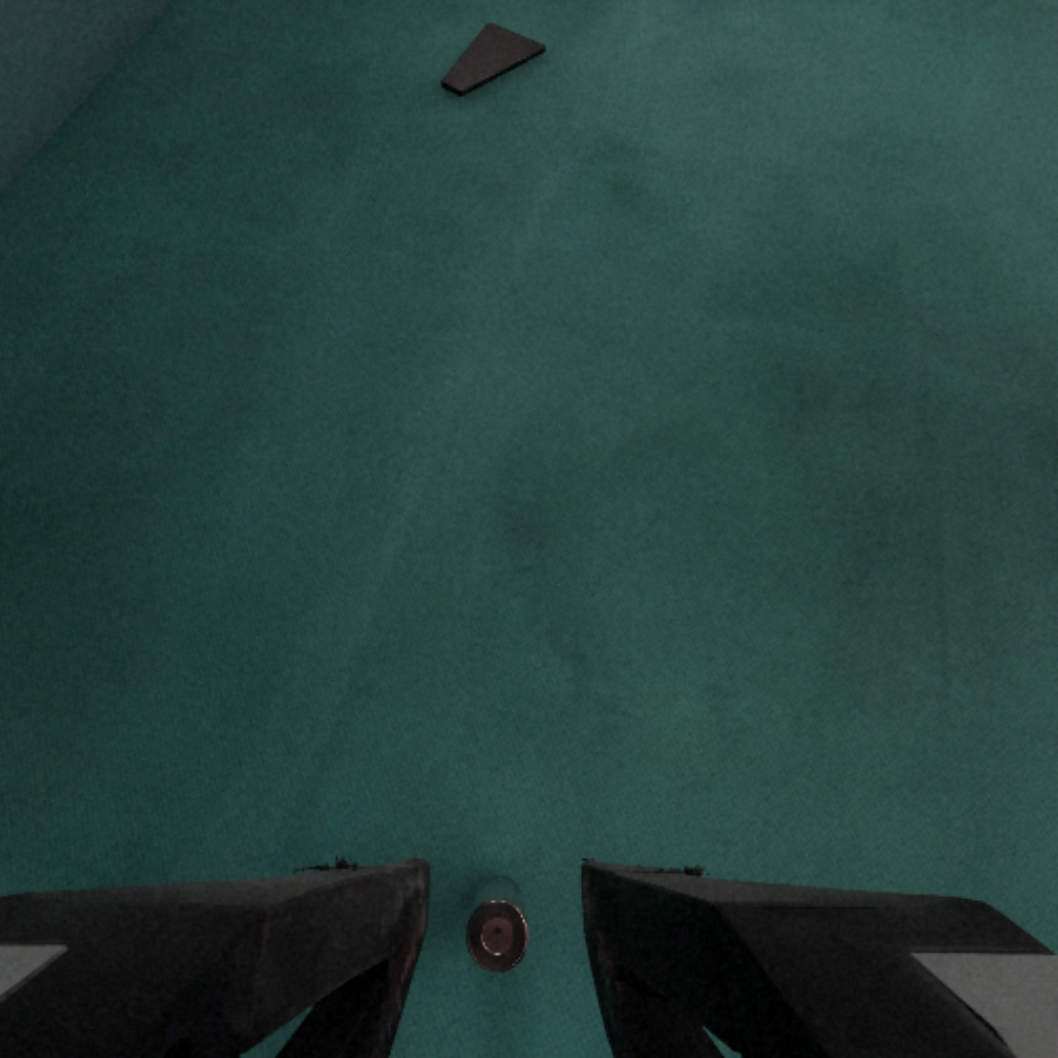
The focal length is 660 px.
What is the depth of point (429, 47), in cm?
32.6
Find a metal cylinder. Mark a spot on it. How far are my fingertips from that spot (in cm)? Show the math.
Where the fingertips would meet: pixel (504, 879), depth ≈ 12.5 cm
Metal cylinder: pixel (496, 924), depth ≈ 12.7 cm
Forward = object depth - fingertip depth = 12.7 - 12.5 = 0.2 cm
Right of the fingertips ≈ -0.2 cm
Down from the fingertips ≈ 1.0 cm
Total distance = √(forward² + right² + down²) = √(0.2² + (-0.2)² + 1.0²) = 1.0 cm
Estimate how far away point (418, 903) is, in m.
0.115
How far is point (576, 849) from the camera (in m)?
0.175
